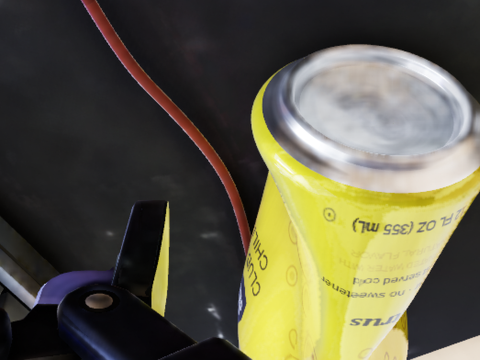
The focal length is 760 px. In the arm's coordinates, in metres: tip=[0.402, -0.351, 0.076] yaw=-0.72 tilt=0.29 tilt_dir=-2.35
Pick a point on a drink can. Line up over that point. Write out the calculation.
Drink can: at (325, 261)
Going straight down, the gripper lands at: (359, 197)
Offset right in the image ≈ -0.006 m
Offset up in the image ≈ -0.020 m
Image right, in the arm's axes = (cos(yaw), sin(yaw)) = (cos(-0.72), sin(-0.72)) = (0.752, -0.659)
Image up, in the arm's axes = (-sin(yaw), cos(yaw)) = (0.659, 0.752)
Move = offset right * image right + offset up * image up = -0.006 * (0.752, -0.659) + (-0.020) * (0.659, 0.752) = (-0.018, -0.011) m
New position = tip + move = (0.402, -0.351) + (-0.018, -0.011) = (0.384, -0.362) m
Length of the move = sqrt((-0.018)^2 + (-0.011)^2) = 0.021 m
Lined up before the move (within 0.02 m)? 0.021 >= 0.02, so no
